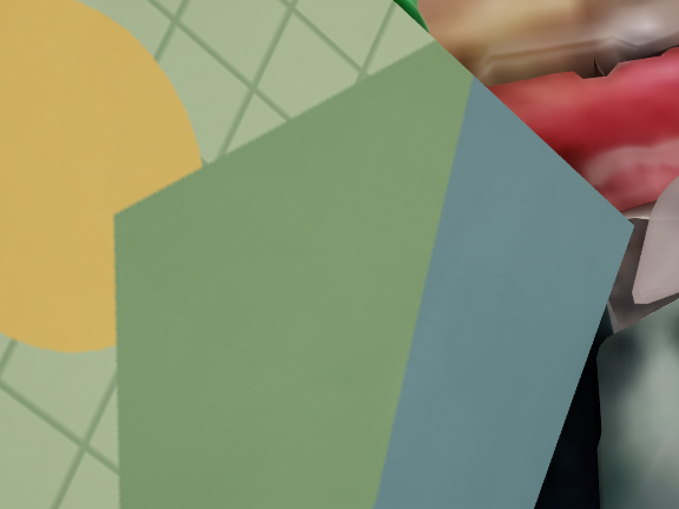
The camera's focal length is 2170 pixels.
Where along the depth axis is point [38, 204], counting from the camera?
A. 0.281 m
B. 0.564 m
A

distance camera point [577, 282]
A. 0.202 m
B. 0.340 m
B

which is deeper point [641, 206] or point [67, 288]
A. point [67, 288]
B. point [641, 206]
B

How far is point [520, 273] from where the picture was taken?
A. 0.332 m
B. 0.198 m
A

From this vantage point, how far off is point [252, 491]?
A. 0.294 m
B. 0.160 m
A

